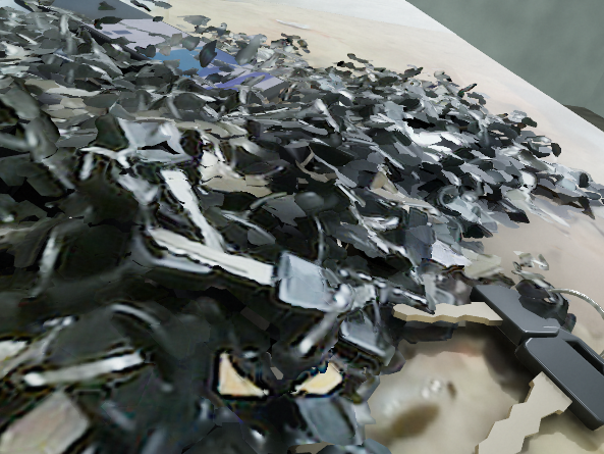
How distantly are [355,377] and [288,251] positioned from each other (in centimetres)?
3.6

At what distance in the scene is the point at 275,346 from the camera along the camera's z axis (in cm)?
9.4

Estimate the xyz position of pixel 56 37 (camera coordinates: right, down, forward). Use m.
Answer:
(-0.104, -0.080, 0.181)

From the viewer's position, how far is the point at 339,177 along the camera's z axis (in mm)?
146

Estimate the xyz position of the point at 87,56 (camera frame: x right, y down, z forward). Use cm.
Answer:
(-10.3, -8.1, 20.5)

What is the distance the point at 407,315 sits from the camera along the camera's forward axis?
126 millimetres

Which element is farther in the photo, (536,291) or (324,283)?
(536,291)

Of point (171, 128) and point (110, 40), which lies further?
point (110, 40)

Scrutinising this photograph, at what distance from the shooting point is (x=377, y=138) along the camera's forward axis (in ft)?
0.559

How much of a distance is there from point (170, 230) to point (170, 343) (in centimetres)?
2.9

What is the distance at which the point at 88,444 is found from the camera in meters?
0.080

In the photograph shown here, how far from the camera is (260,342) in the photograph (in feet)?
0.337

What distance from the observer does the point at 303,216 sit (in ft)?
0.400

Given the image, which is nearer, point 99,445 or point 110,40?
point 99,445

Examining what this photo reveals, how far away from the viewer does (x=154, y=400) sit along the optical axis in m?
0.086

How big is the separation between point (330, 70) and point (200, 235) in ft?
0.810

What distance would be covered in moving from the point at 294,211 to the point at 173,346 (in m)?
0.049

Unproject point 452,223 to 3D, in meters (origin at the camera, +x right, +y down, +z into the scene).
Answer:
(0.060, -0.001, 0.172)

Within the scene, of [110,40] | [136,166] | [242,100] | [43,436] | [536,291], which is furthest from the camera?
[110,40]

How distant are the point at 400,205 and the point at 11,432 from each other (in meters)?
0.124

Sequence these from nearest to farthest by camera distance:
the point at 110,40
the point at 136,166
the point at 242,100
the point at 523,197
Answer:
the point at 136,166
the point at 242,100
the point at 523,197
the point at 110,40

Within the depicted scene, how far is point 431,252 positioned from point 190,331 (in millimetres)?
88

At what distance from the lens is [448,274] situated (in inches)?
6.24
